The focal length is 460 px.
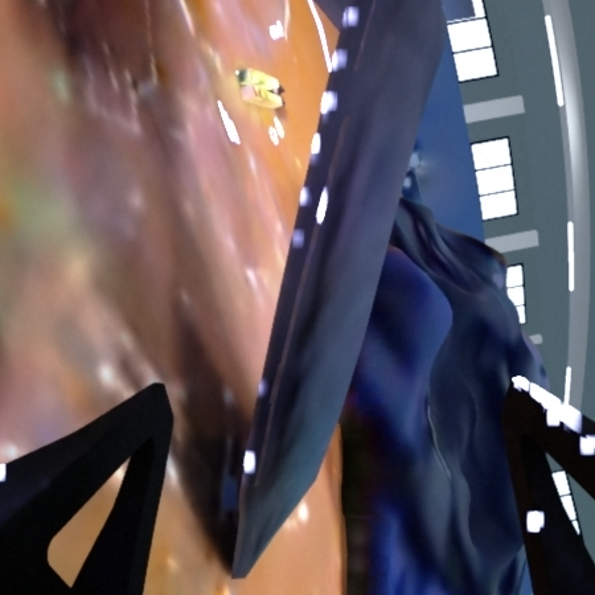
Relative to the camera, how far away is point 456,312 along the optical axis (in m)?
0.564

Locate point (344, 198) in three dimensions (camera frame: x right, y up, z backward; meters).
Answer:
(0.013, 0.027, -0.125)

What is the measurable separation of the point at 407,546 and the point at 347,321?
1.129ft

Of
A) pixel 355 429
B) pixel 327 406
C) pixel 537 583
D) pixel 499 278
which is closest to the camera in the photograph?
pixel 537 583

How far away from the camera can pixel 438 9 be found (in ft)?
0.385

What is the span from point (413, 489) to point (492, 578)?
0.214m

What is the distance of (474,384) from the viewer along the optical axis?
0.612 m

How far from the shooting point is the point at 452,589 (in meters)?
0.403

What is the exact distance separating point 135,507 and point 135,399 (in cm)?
2.6

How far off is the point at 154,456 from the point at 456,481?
42.9 cm

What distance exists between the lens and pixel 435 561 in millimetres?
402

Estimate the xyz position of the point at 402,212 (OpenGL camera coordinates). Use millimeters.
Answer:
(159, 129, -684)

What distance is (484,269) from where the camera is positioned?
0.742 metres

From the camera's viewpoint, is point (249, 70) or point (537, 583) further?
point (249, 70)

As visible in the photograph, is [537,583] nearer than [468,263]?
Yes

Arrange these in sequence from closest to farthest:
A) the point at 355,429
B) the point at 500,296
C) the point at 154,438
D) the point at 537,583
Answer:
1. the point at 537,583
2. the point at 154,438
3. the point at 355,429
4. the point at 500,296

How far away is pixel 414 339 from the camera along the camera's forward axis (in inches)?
17.27

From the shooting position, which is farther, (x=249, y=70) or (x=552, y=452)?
(x=249, y=70)

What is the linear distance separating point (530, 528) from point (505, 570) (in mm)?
595

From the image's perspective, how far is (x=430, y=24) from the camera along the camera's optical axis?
116 millimetres

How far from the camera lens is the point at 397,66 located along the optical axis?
11.6 cm

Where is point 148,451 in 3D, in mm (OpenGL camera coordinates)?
(-37, -39, -108)
